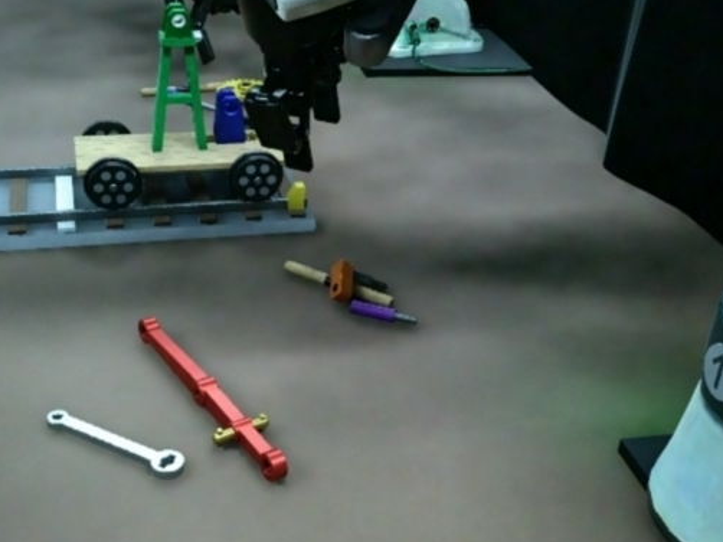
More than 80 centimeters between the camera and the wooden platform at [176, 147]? yes
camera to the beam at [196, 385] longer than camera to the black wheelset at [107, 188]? no
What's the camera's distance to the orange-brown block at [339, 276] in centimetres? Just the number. 87.3
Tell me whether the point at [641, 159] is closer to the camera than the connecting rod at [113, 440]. no
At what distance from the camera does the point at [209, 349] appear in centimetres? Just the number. 80.4
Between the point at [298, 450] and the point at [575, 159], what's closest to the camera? point at [298, 450]
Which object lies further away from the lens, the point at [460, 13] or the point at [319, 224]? point at [460, 13]
